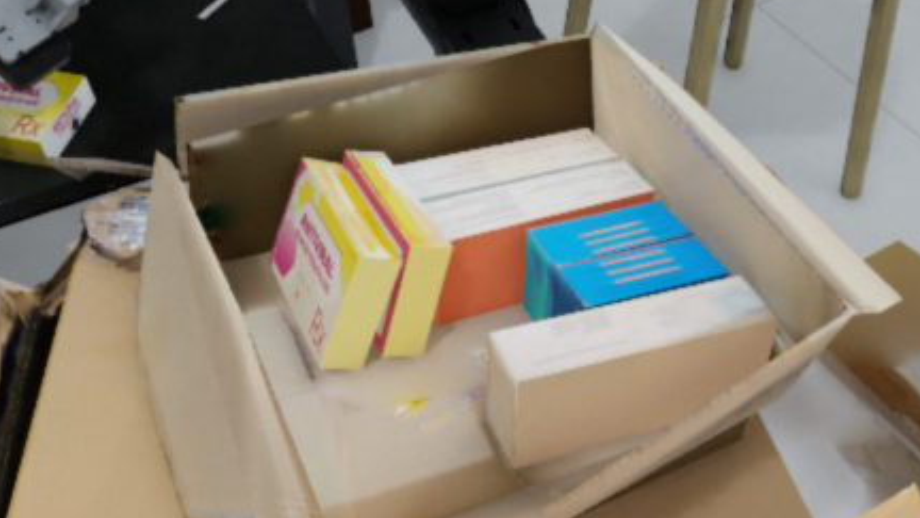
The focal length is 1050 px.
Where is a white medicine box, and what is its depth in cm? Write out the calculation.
Location: (586, 376)
Edge pixels: (487, 404), (775, 332)
Apparent size = sqrt((775 - 487)**2 + (404 - 332)**2) = 297 px
Real size ~ 15.0 cm
Distance from the camera = focal length * real size / apparent size = 1050 * 15.0 / 297 = 53.0 cm
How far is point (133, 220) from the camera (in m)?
0.63
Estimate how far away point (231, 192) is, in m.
0.59
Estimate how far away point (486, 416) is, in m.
0.55
